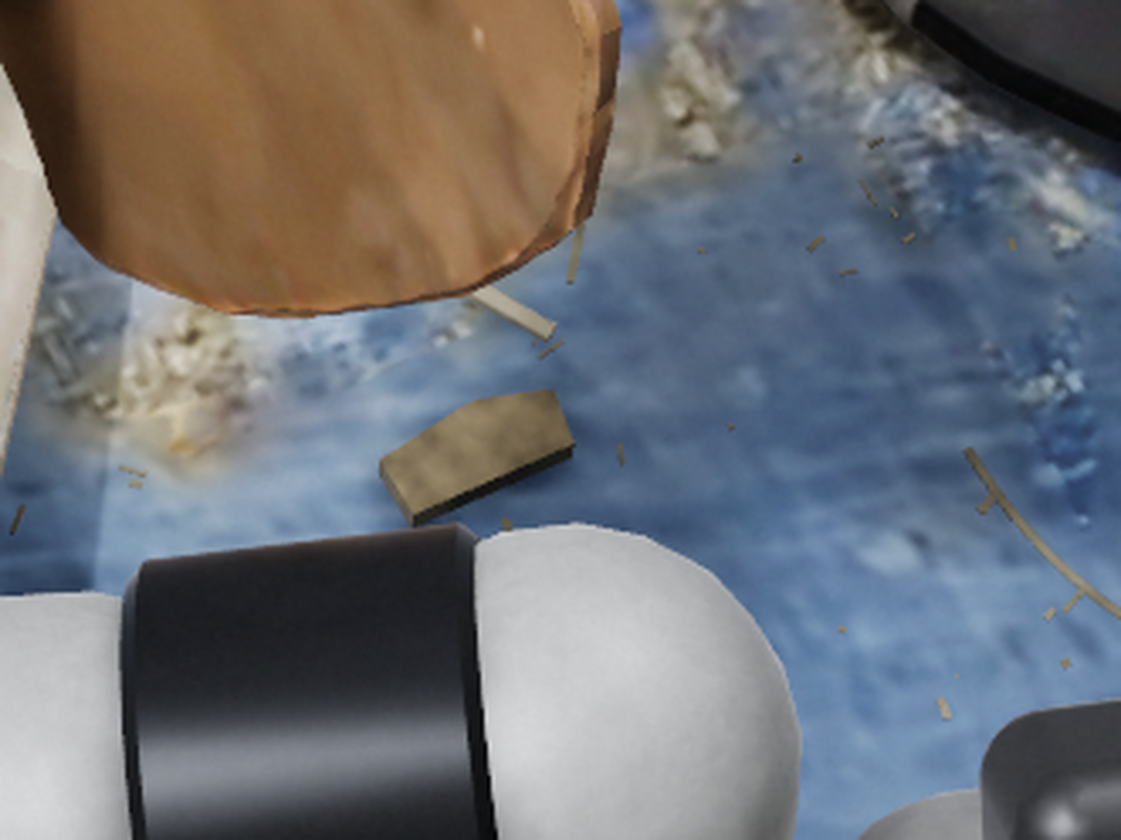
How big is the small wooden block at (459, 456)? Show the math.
Actual size ≈ 5.7 cm
Endpoints: (386, 489), (561, 411)
Size in pixels = √((561 − 386)² + (489 − 411)²) = 192 px
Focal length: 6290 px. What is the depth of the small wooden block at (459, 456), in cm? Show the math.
Distance = focal length × actual size ÷ size in pixels = 6290 × 5.7 ÷ 192 = 186.7 cm
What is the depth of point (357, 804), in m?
1.069
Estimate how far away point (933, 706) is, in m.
1.853
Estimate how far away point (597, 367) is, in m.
1.894
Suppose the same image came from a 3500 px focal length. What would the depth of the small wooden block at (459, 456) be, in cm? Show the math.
Distance = focal length × actual size ÷ size in pixels = 3500 × 5.7 ÷ 192 = 103.9 cm
